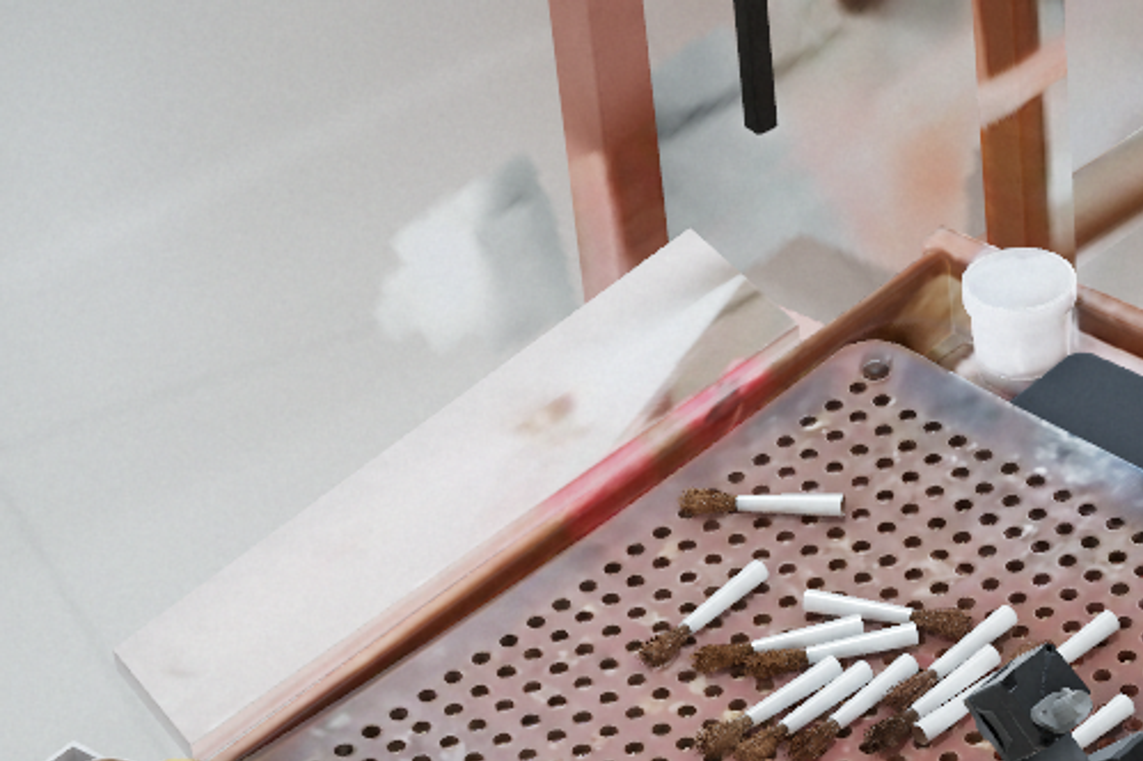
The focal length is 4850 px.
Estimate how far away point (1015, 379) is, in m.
2.011
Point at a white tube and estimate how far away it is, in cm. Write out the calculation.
Location: (901, 615)
Opposite edges: (804, 595), (970, 625)
Span in pixels = sqrt((970 - 804)^2 + (625 - 595)^2) = 169 px
Actual span: about 6.5 cm
Depth = focal length * actual span / span in pixels = 4850 * 6.5 / 169 = 186.5 cm
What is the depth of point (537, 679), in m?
1.829
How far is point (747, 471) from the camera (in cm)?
191.8
